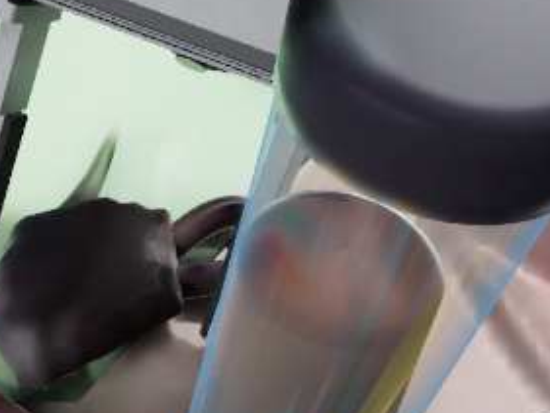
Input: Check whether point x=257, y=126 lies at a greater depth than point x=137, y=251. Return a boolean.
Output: true
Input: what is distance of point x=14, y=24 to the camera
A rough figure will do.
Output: about 39 cm
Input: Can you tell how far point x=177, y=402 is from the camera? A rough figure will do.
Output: about 39 cm
